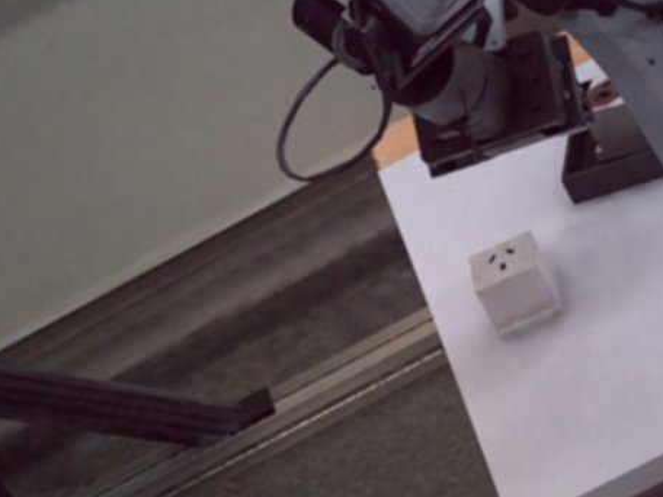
how far the surface at <608, 448> from the socket at <518, 302>
(Unit: meters) Answer in JSON. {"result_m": 0.17}
How far from the camera would you say the socket at <518, 302> is in meters? Answer in JSON. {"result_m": 2.24}
Is the gap between the camera and the surface at <532, 337> smaller than 1 m? Answer in JSON. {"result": false}
What's the z-distance of the surface at <608, 448> from the camera in meters? Answer in JSON. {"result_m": 2.10}
